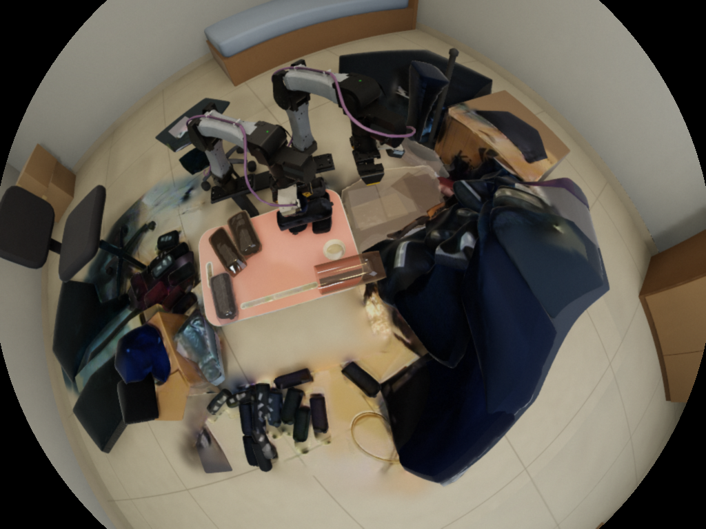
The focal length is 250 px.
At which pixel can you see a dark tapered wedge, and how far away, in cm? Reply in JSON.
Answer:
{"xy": [427, 81], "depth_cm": 70.6}

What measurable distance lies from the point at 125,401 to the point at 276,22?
2.669 meters

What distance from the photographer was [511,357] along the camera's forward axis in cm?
57.9

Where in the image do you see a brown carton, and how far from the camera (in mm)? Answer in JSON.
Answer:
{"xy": [458, 132], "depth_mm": 958}

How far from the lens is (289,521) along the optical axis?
0.722 m

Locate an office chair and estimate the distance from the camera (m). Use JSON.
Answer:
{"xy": [84, 228], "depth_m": 0.687}

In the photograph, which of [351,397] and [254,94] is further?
[254,94]

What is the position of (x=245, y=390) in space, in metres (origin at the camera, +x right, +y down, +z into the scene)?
(-0.476, 0.559, 0.940)

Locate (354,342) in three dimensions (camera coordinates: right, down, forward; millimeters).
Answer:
(4, 321, 988)

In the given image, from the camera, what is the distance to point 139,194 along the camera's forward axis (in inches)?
51.86

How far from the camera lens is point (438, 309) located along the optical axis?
71.3 cm

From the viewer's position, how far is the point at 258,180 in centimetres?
121.8

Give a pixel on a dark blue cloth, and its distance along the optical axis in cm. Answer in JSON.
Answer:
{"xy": [449, 339], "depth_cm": 70.7}

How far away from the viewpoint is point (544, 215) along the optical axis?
631 millimetres

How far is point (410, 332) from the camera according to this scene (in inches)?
38.92

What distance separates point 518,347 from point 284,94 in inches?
36.68

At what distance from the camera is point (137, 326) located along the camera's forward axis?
2.995 ft

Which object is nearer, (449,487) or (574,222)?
(574,222)

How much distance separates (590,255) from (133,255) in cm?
235.3

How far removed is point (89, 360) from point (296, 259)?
5.719ft
